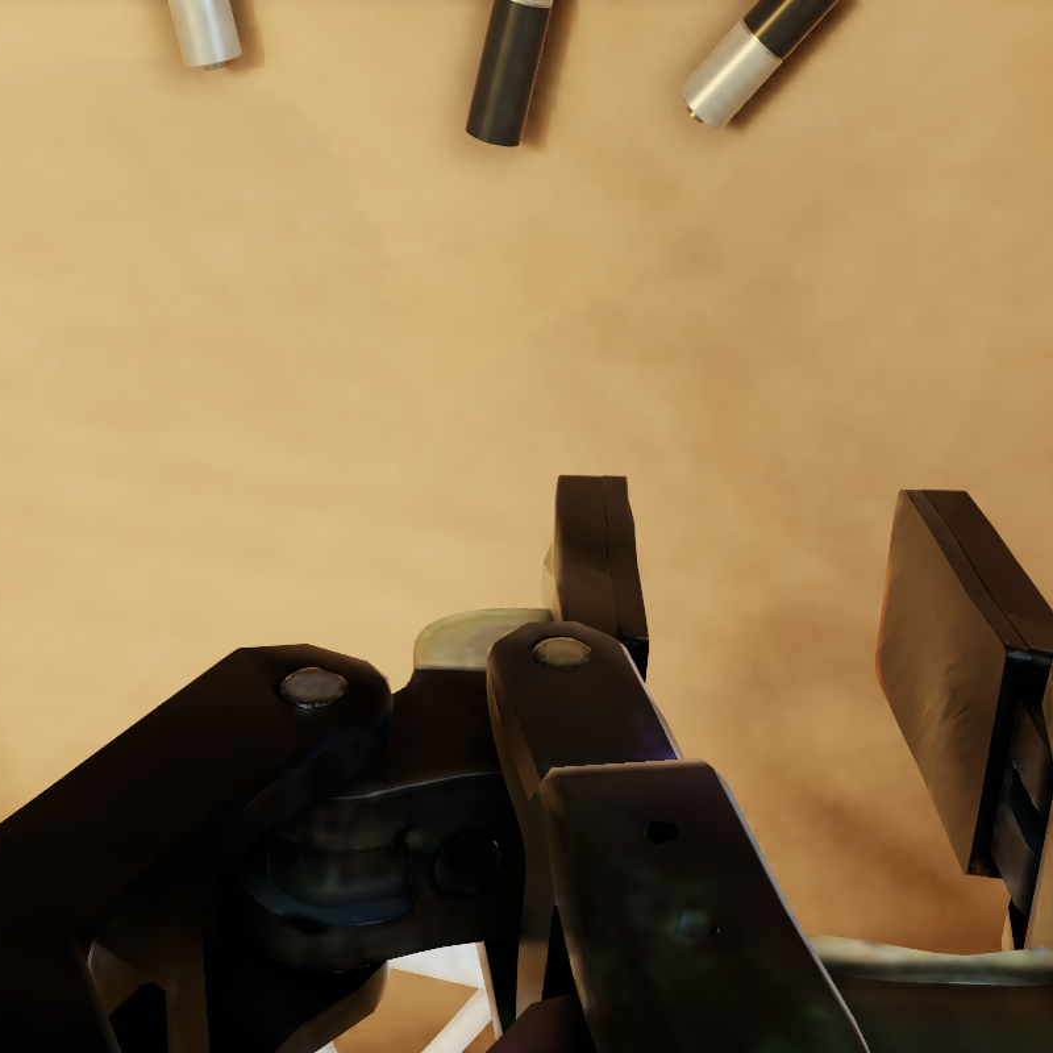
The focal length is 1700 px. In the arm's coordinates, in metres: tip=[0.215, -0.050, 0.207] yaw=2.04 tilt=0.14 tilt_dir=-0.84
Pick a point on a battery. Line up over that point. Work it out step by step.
Battery: at (761, 44)
Spot straight below the gripper: (759, 188)
Error right in the picture ~ -0.003 m
Error up in the picture ~ 0.027 m
Picture right, in the arm's axes = (cos(yaw), sin(yaw)) = (cos(2.04), sin(2.04)) = (-0.452, 0.892)
Picture up, in the arm's axes = (-sin(yaw), cos(yaw)) = (-0.892, -0.452)
Move = error right * picture right + error up * picture up = -0.003 * (-0.452, 0.892) + 0.027 * (-0.892, -0.452) = (-0.023, -0.015) m
New position = tip + move = (0.215, -0.050) + (-0.023, -0.015) = (0.192, -0.065) m
Length of the move = sqrt((-0.023)**2 + (-0.015)**2) = 0.027 m
Lined up already (within 0.02 m)? 0.027 >= 0.02, so no
